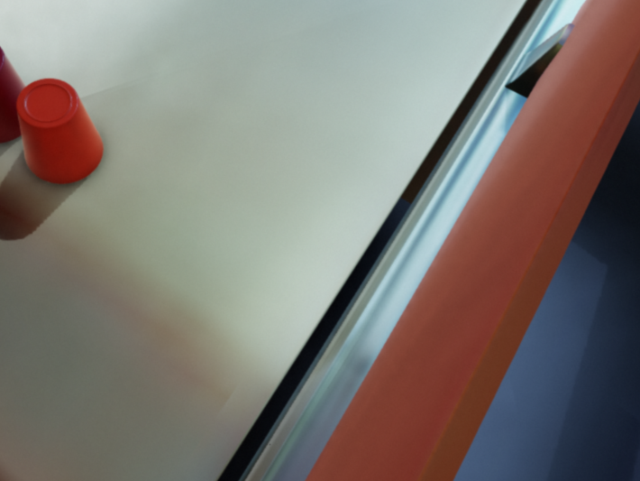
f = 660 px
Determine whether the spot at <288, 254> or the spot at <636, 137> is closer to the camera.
The spot at <288, 254> is closer.

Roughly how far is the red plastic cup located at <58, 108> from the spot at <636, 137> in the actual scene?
It comes to 1555 millimeters.

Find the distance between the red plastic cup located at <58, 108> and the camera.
Roughly 563 millimeters.

